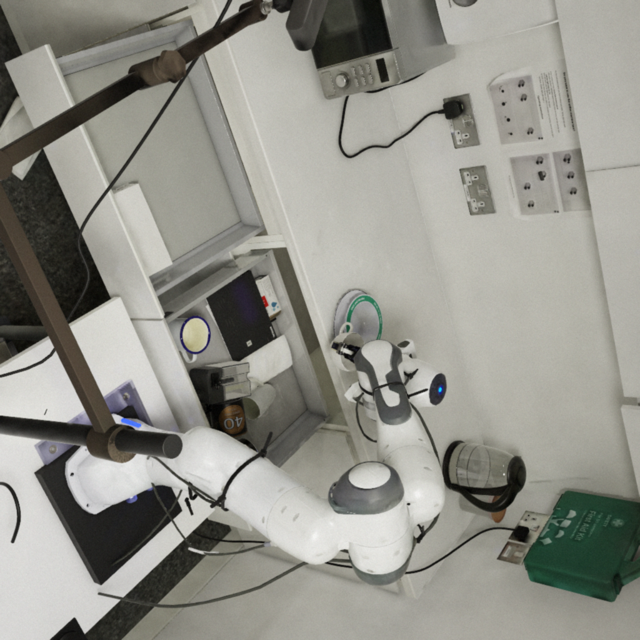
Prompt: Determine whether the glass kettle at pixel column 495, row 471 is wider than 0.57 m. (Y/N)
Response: N

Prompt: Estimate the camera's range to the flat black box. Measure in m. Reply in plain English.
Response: From where the picture was taken, the flat black box is about 1.96 m away.

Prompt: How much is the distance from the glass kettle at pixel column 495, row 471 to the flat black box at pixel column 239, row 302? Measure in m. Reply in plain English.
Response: The segment joining the glass kettle at pixel column 495, row 471 and the flat black box at pixel column 239, row 302 has a length of 0.98 m.

